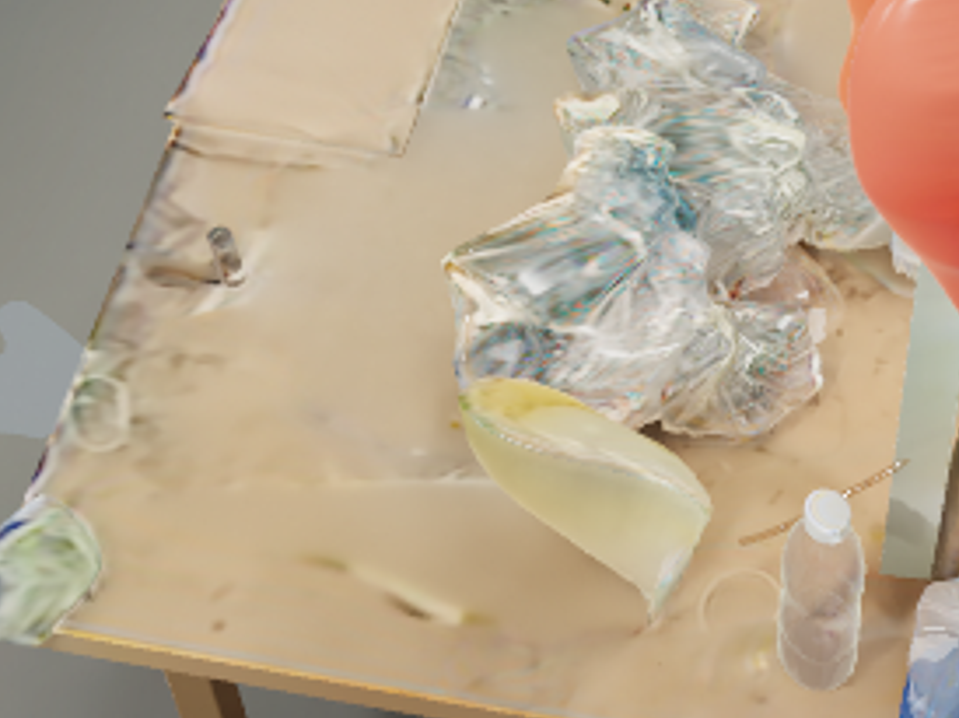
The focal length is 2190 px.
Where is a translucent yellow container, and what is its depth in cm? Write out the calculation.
Pixel: (582, 471)
Edge pixels: (487, 378), (689, 565)
Apparent size = √((689 − 487)² + (565 − 378)²) = 275 px
Real size ≈ 20.4 cm
Distance = focal length × real size / apparent size = 2190 × 20.4 / 275 = 162.5 cm
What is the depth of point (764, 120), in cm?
188.6
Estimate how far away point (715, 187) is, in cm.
187.5
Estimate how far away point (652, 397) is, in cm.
180.6
